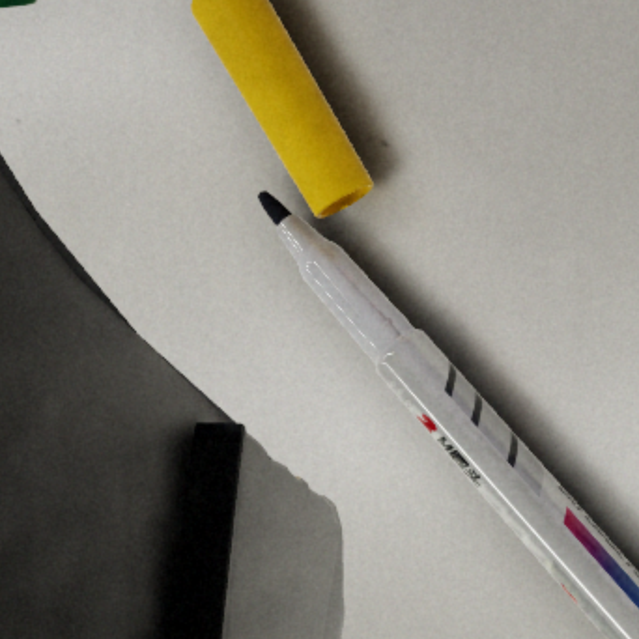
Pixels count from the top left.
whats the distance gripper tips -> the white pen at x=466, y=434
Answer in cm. 8.9 cm
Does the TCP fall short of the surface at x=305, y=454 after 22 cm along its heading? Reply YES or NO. NO
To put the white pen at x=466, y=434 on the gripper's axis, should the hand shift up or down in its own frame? down
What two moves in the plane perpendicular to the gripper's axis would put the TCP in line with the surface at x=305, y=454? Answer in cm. left by 3.4 cm; down by 6.1 cm
